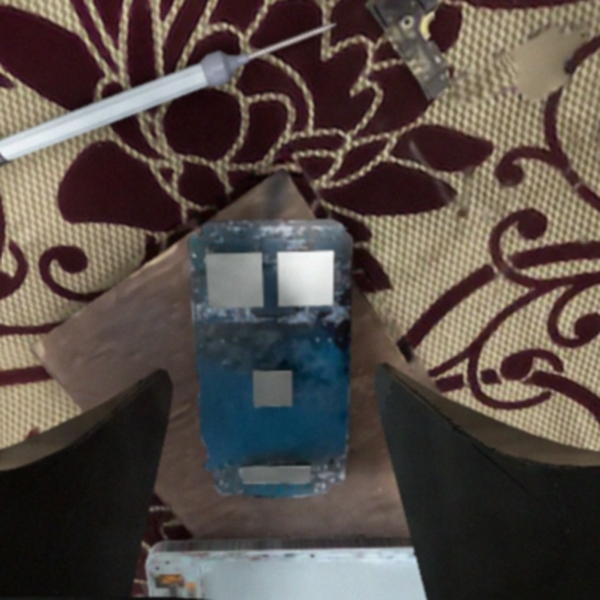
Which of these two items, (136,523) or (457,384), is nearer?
(136,523)

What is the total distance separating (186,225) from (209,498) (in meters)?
0.114

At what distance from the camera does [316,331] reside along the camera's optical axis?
161 mm

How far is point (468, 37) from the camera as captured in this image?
159 millimetres

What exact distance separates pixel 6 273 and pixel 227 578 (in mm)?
159

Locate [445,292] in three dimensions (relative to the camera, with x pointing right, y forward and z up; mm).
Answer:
(59, 183, 3)

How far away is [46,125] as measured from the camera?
14.9cm

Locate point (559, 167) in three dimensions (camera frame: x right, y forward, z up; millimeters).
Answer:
(97, 172, 50)

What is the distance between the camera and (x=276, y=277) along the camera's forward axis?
154mm

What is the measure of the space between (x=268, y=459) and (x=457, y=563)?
0.310 feet

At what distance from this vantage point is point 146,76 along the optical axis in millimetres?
153

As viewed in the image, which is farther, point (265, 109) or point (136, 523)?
point (265, 109)

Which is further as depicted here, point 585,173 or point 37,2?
point 585,173

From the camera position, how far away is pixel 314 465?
6.92 inches

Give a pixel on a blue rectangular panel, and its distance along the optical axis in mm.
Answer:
(262, 372), 162 mm

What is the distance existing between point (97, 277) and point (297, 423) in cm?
10.0

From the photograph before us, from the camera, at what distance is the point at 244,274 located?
0.496 ft

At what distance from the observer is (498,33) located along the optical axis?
0.520 feet
